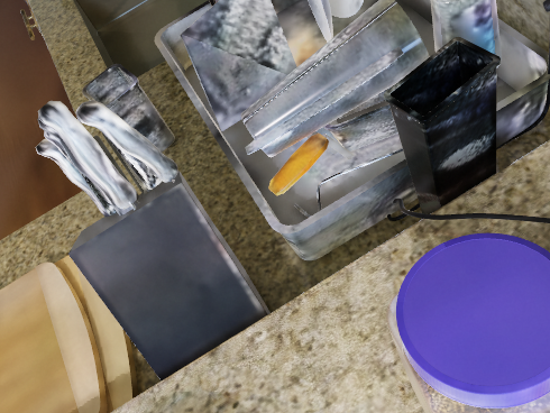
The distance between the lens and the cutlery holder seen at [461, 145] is 67.0cm.
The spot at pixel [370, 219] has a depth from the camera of 80.0cm.
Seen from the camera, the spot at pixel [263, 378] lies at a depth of 60.8cm.
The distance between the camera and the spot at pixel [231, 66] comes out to 80.7cm.
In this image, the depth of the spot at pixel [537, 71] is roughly 79.8cm.
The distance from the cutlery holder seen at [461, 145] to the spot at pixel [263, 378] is 31.9cm.
